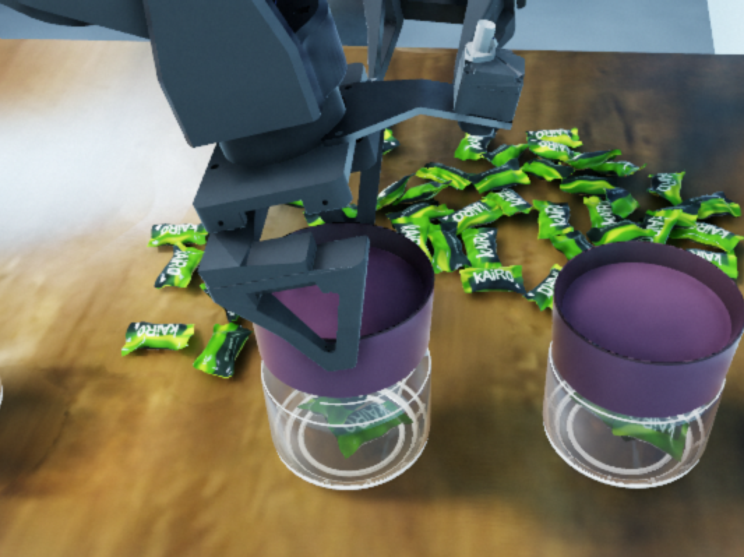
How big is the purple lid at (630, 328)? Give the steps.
True size ≈ 9.0 cm
Endpoints: (551, 326), (742, 333)
Apparent size = √((742 - 551)² + (333 - 326)²) = 191 px
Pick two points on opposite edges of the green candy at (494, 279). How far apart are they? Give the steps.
True size ≈ 4.2 cm
Endpoints: (460, 279), (523, 279)
Apparent size = 523 - 460 = 63 px
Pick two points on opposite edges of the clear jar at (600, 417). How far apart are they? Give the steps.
True size ≈ 8.5 cm
Endpoints: (543, 406), (707, 439)
Apparent size = √((707 - 543)² + (439 - 406)²) = 167 px
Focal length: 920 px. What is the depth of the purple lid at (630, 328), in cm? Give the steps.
Distance = focal length · true size / apparent size = 920 · 9.0 / 191 = 43.4 cm
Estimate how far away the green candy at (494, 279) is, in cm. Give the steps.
Distance = focal length · true size / apparent size = 920 · 4.2 / 63 = 61.3 cm
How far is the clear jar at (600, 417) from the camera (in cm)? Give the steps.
Distance = focal length · true size / apparent size = 920 · 8.5 / 167 = 46.8 cm
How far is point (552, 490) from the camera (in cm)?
49.6
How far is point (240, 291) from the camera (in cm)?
37.4
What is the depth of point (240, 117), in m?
0.360
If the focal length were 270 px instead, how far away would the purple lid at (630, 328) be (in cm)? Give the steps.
Distance = focal length · true size / apparent size = 270 · 9.0 / 191 = 12.7 cm
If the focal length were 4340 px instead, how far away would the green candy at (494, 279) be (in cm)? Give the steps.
Distance = focal length · true size / apparent size = 4340 · 4.2 / 63 = 289.3 cm
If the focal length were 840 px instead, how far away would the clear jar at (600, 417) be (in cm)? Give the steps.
Distance = focal length · true size / apparent size = 840 · 8.5 / 167 = 42.8 cm
